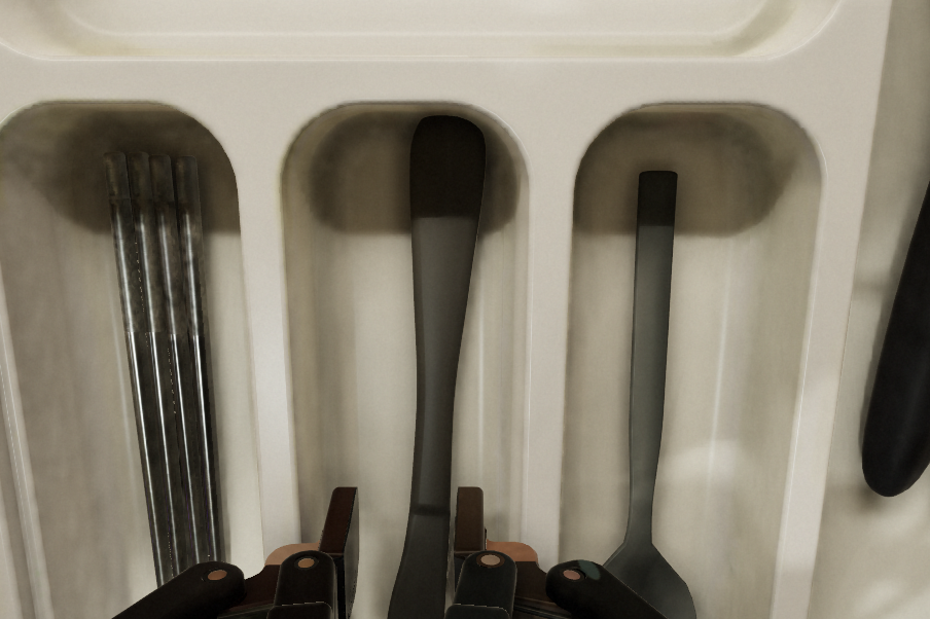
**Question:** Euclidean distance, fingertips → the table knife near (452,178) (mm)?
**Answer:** 93 mm

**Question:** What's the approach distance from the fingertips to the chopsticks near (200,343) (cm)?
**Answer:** 0.8 cm

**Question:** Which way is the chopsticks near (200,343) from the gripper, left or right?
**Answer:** Left

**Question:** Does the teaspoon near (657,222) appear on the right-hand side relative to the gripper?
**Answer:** Yes

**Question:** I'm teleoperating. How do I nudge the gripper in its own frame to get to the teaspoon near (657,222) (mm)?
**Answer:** Right by 65 mm / up by 81 mm / forward by 9 mm

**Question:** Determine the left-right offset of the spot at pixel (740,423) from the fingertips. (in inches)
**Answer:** Right by 3.6 in

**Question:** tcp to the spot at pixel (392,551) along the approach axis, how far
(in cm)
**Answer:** 1.4 cm

